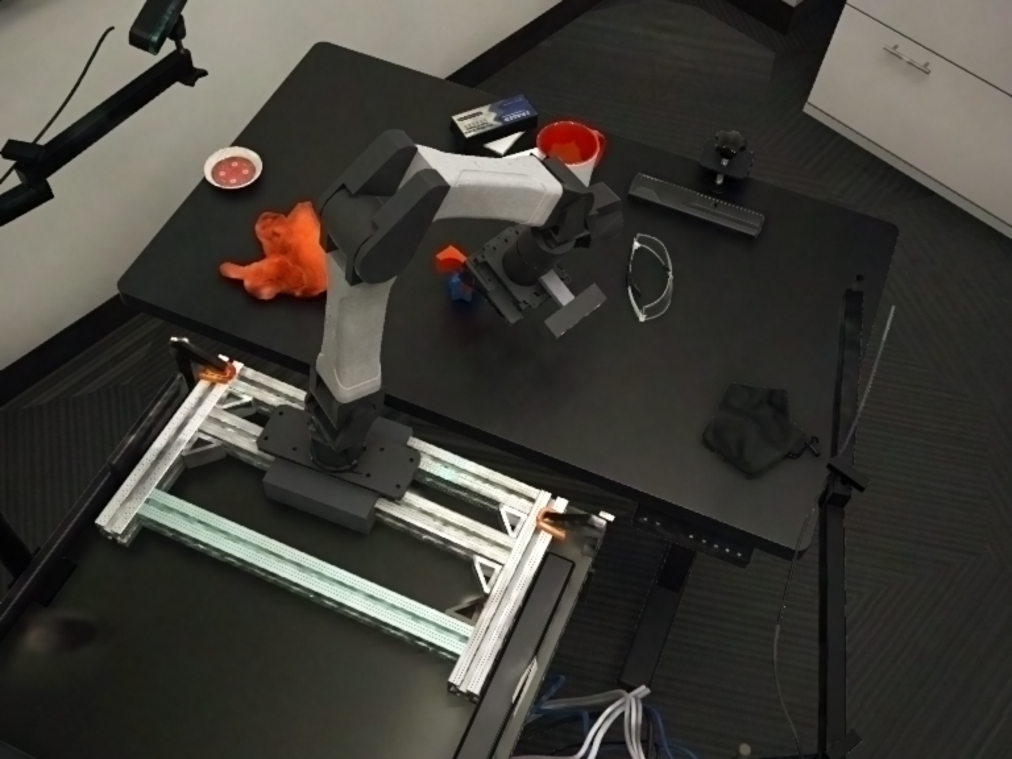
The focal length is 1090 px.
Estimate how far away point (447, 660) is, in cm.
126.9
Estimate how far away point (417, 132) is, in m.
1.71
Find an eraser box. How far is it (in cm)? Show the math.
Position in the image: (526, 119)
Edge pixels: (453, 135), (534, 108)
Size in pixels = √((534 - 453)² + (135 - 108)²) = 85 px
True size ≈ 13.5 cm
Distance from the camera = focal length · true size / size in pixels = 1090 · 13.5 / 85 = 173.1 cm
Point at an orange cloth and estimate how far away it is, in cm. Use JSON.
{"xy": [293, 244], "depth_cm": 152.9}
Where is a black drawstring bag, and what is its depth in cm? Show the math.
Position in the image: (743, 426)
Edge pixels: (723, 392), (787, 457)
Size in pixels = √((787 - 723)² + (457 - 392)²) = 91 px
True size ≈ 11.8 cm
Distance from the camera = focal length · true size / size in pixels = 1090 · 11.8 / 91 = 141.3 cm
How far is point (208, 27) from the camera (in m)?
2.15
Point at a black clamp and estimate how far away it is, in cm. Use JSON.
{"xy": [724, 152], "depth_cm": 160.2}
